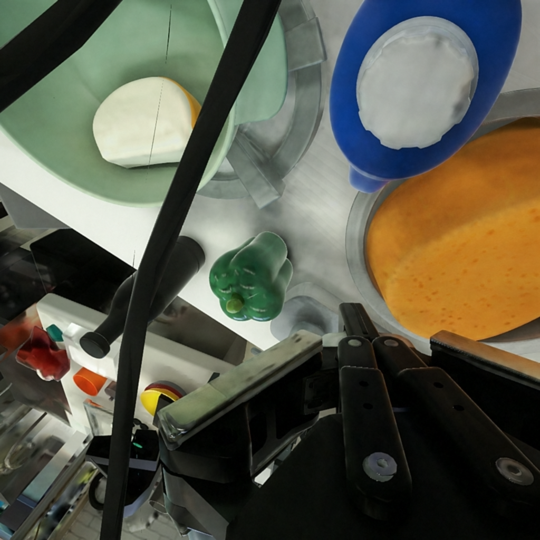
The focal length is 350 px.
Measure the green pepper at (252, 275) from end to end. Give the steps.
Physical size: about 5.1 cm
Endpoints: (237, 247), (275, 317)
Apparent size = sqrt((275 - 237)^2 + (317 - 247)^2) = 80 px
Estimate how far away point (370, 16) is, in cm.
8.4
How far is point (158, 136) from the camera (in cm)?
16.1
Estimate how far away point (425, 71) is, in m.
0.06
